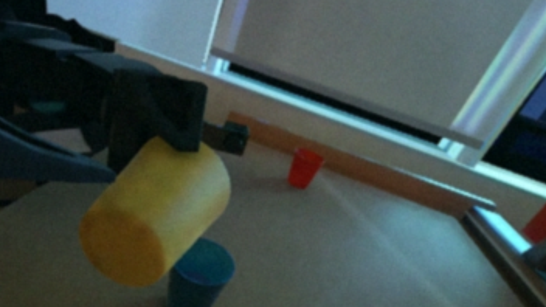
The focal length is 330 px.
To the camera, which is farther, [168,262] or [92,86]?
[92,86]

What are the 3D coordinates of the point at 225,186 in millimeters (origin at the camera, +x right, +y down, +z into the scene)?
(-35, 24, 223)

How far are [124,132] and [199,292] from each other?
19.2 centimetres

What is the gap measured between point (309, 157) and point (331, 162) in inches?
7.65

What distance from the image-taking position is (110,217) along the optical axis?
5.97 inches

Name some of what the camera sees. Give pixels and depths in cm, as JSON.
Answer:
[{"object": "blue plastic cup", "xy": [196, 269], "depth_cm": 40.4}, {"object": "orange-red plastic cup", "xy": [309, 169], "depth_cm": 81.4}, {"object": "yellow plastic cup", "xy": [146, 241], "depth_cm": 15.4}]

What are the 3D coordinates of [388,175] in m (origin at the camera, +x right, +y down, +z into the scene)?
(0.324, 0.077, 1.052)

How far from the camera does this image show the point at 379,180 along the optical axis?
105.9 cm

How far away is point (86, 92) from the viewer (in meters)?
0.327

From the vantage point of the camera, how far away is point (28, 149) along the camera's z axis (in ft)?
0.267

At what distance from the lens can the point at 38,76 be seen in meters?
0.347

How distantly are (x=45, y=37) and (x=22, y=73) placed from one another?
0.272ft

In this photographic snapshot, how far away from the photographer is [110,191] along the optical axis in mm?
163

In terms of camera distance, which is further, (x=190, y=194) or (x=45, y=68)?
(x=45, y=68)

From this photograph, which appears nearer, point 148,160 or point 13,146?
point 13,146

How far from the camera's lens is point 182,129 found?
299 millimetres

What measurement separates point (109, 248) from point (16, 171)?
0.095 metres

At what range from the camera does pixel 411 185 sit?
1.056 metres
